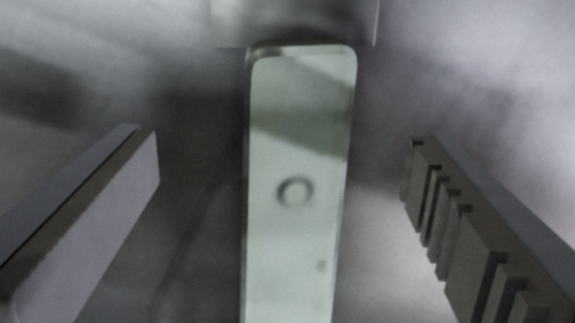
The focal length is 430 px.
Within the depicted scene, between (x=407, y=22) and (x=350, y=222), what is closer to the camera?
(x=407, y=22)

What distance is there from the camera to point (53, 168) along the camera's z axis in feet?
0.299

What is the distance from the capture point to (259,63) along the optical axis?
0.230 ft

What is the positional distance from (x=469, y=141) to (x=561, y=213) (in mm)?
44

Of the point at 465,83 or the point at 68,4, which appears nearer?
the point at 68,4

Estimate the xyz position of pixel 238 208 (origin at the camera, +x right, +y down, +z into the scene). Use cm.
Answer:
(-1.2, 1.1, 10.5)

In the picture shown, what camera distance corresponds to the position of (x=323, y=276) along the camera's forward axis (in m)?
0.097

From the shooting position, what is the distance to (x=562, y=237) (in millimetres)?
133

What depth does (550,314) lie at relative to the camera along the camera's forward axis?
3.8 centimetres

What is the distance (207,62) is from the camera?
0.087m

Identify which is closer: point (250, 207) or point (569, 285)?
point (569, 285)

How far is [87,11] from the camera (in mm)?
78

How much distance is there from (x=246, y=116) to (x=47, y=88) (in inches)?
1.61

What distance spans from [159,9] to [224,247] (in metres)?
0.059

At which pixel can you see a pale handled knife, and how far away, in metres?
[284,83], 0.073 metres

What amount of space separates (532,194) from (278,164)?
81 mm

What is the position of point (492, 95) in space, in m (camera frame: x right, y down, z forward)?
(0.048, -0.015, 0.103)

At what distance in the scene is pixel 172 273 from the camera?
11.1 cm
